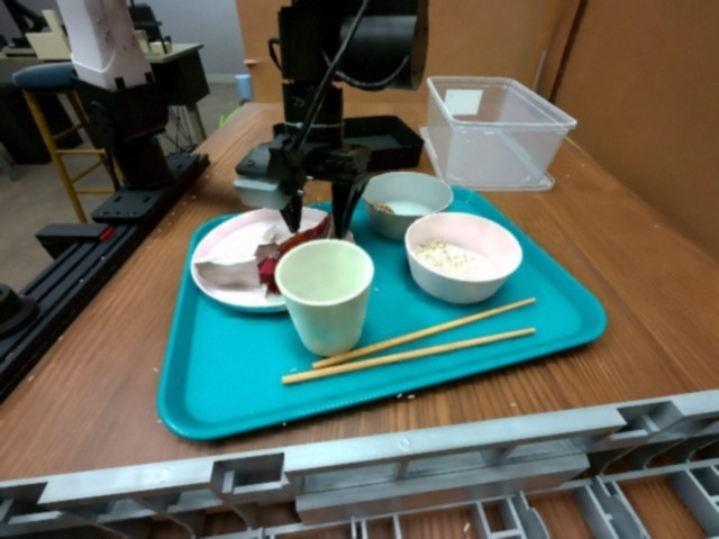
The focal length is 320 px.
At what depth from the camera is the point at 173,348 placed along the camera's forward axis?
27.8 centimetres

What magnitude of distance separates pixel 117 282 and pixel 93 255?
4.5 cm

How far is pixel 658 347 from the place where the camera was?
0.991 ft

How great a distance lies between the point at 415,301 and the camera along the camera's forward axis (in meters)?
0.34

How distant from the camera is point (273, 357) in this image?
0.943 ft

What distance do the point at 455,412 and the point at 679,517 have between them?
0.15 meters

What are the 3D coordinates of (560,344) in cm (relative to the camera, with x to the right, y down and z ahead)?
(17.7, 6.6, 28.0)

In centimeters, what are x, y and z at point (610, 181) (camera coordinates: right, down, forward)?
(44.2, -15.5, 55.8)

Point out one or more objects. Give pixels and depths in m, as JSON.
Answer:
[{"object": "clear plastic bin", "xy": [508, 126], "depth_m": 0.455}, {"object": "pale pink bowl", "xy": [499, 241], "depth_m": 0.360}, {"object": "cream cup", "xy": [340, 289], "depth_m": 0.306}, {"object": "grey dishwasher rack", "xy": [370, 480], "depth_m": 0.163}, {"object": "white crumpled napkin", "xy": [242, 257], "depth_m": 0.323}]

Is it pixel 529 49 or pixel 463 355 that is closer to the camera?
pixel 463 355

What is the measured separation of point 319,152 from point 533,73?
2.812 ft

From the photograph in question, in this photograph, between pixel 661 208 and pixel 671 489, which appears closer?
pixel 671 489

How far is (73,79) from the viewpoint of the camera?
0.36 metres

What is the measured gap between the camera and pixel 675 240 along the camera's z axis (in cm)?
42.8

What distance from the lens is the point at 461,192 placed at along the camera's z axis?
1.621ft

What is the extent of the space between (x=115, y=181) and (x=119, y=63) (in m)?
0.17

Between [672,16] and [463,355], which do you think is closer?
[463,355]

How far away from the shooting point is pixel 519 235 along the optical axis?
0.41m
